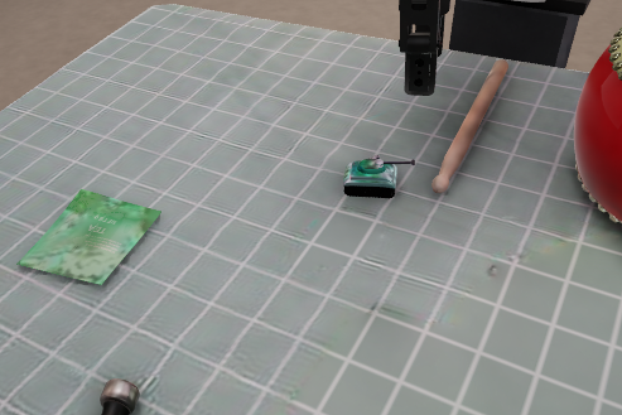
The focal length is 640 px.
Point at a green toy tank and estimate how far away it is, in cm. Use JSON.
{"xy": [371, 177], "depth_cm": 55.4}
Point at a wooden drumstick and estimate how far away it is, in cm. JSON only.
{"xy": [495, 80], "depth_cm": 66.4}
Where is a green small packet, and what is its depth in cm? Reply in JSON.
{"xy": [104, 241], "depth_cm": 54.3}
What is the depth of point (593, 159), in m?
0.49
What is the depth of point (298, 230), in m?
0.55
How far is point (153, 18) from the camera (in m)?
0.88
